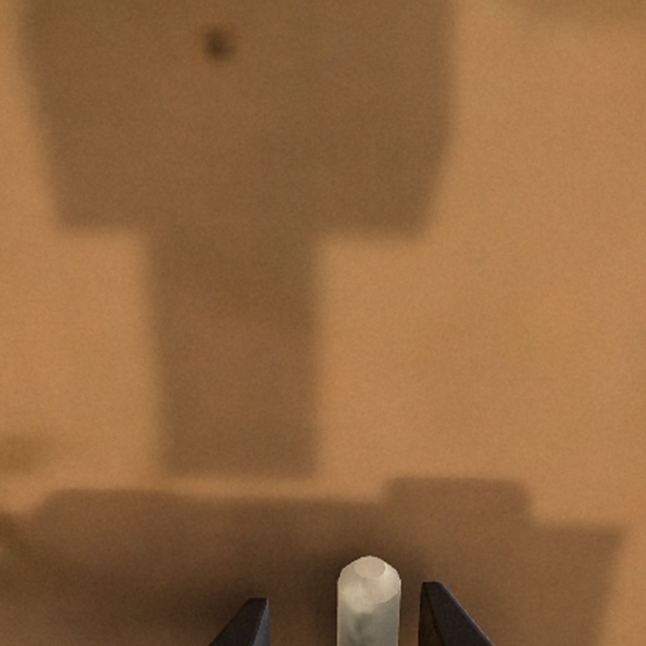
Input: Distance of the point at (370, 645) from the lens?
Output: The camera sees the point at (370, 645) at a depth of 103 millimetres.
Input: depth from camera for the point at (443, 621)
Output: The distance between the lens and the point at (443, 621) is 89 millimetres.
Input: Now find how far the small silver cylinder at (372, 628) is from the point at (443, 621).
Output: The point at (443, 621) and the small silver cylinder at (372, 628) sit about 16 millimetres from each other.
